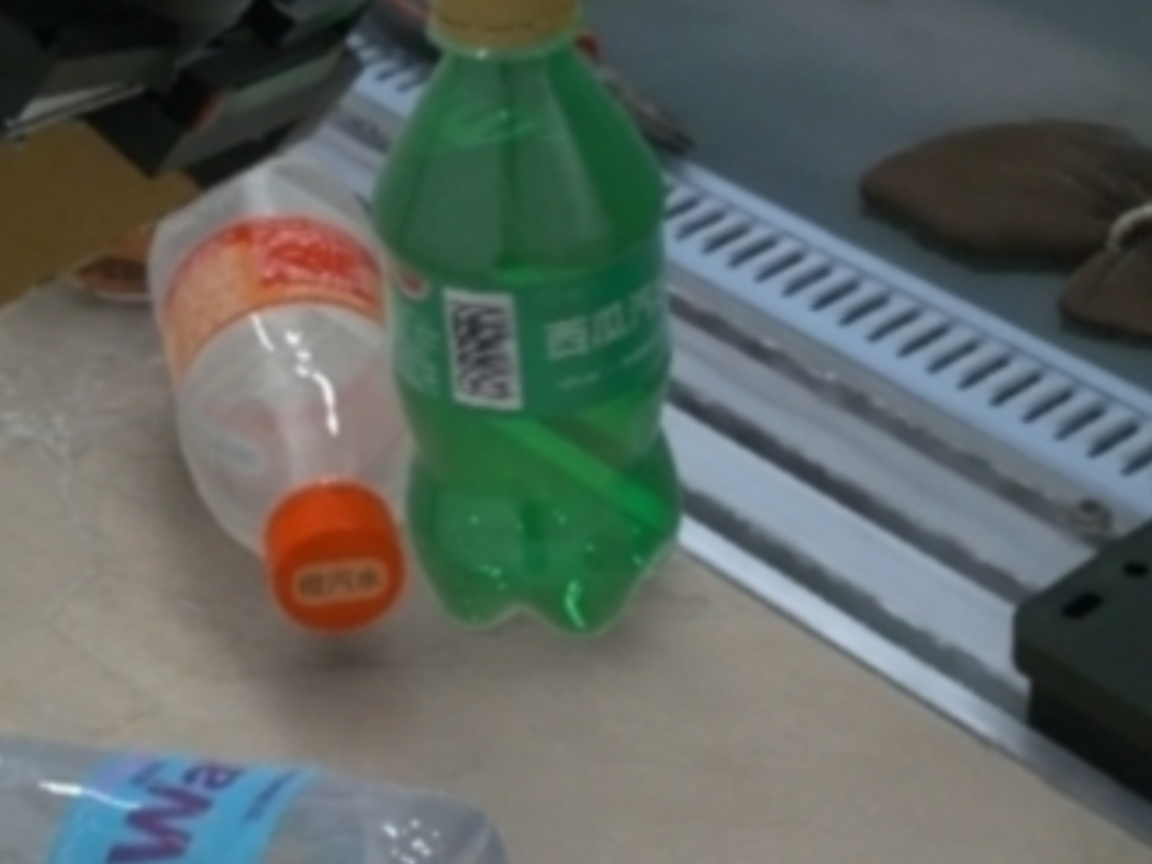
Query: Determine the physical width of the green plastic bottle @ column 533, row 257.
Result: Approximately 6.0 cm.
Query: Please compute the straight-line distance between the green plastic bottle @ column 533, row 257 and the brown cloth pouch @ column 1069, row 208.
Result: Approximately 24.1 cm.
